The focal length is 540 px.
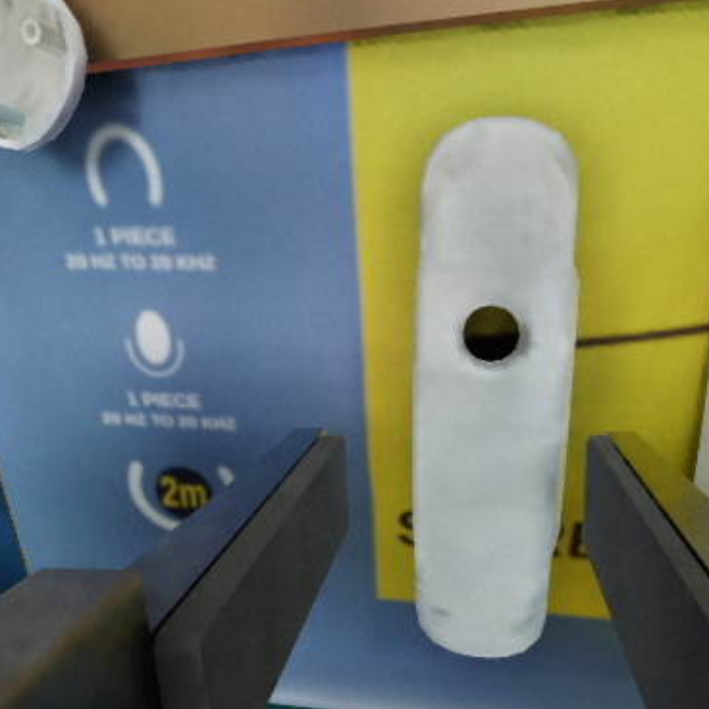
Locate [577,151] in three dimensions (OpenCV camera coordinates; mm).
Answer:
(36, -32, 84)

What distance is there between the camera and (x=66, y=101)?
92 mm

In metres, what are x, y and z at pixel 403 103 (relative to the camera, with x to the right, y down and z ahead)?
(0.009, -0.039, 0.091)

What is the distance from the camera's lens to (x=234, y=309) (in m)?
0.109

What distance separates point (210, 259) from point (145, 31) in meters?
0.035

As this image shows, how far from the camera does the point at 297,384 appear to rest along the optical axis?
109mm

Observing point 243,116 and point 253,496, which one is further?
point 243,116

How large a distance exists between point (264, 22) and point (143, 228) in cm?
4.2

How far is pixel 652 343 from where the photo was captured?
87 millimetres

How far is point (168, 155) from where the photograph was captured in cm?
10.5

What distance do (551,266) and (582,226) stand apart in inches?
0.52

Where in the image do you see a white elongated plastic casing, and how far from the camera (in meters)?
[476, 513], 0.087 meters

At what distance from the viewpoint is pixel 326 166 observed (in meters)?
0.097

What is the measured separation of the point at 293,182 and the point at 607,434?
67 mm

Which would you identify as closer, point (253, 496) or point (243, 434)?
point (253, 496)

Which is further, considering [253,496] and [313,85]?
[313,85]

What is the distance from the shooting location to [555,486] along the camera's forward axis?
83mm

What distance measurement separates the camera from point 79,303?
0.390 feet
